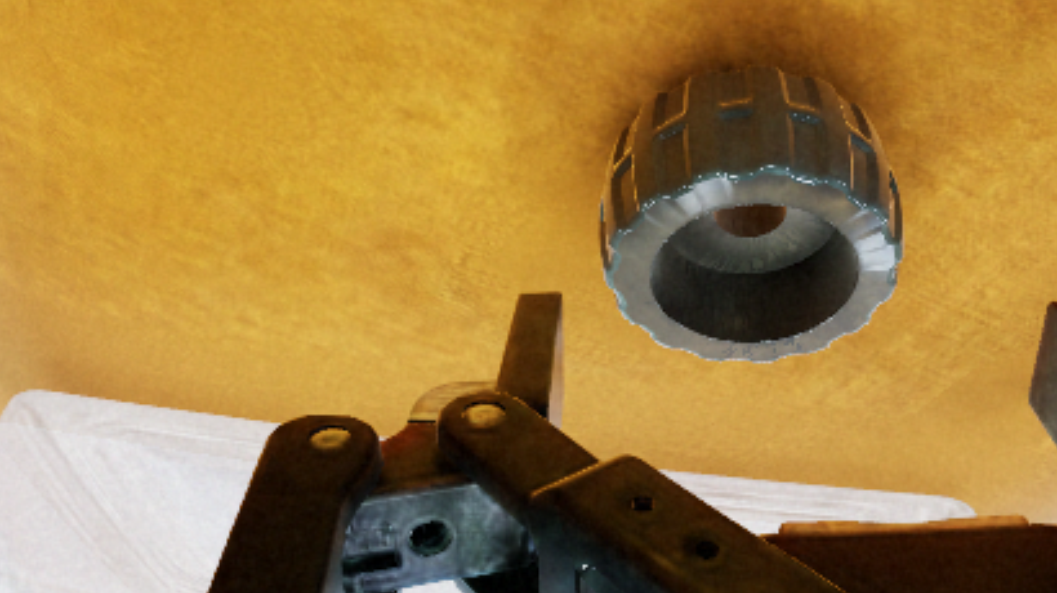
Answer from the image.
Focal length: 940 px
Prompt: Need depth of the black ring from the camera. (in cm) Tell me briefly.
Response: Roughly 16.0cm from the viewpoint.

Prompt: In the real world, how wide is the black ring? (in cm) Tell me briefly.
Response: Maybe 5.7cm.

